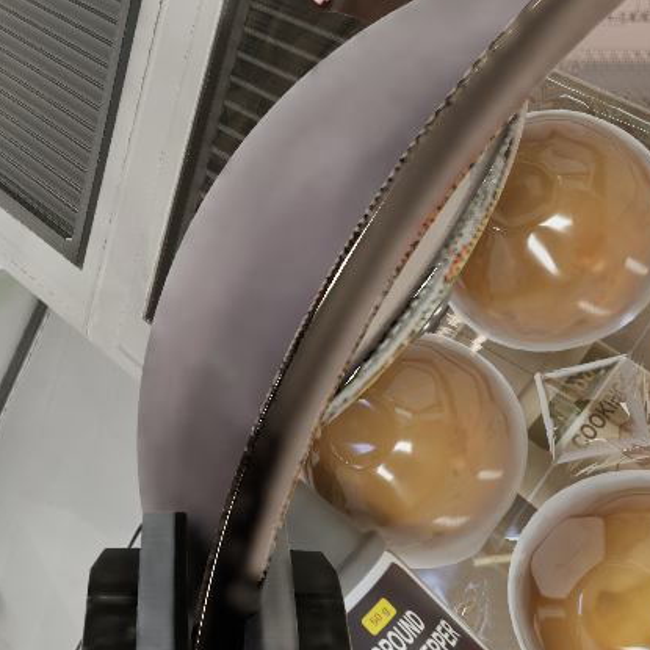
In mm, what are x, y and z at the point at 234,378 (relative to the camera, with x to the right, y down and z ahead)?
(-12, 7, 160)

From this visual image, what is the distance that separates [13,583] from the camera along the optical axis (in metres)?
1.147

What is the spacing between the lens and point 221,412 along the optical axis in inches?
6.35

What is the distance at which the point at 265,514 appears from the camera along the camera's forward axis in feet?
0.458

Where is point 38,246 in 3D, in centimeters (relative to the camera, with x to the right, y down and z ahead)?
(-16.6, -4.5, 68.6)

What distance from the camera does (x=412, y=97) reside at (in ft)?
0.523

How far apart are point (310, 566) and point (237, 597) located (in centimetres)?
2.3

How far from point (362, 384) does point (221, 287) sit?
0.029 meters

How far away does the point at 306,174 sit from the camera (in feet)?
0.545

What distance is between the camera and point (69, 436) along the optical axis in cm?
113.4

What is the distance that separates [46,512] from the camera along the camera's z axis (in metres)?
1.135

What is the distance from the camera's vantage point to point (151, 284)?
61.0 centimetres

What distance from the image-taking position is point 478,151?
0.139 m

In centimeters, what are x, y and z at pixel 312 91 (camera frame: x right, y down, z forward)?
(-0.2, -3.5, 18.5)
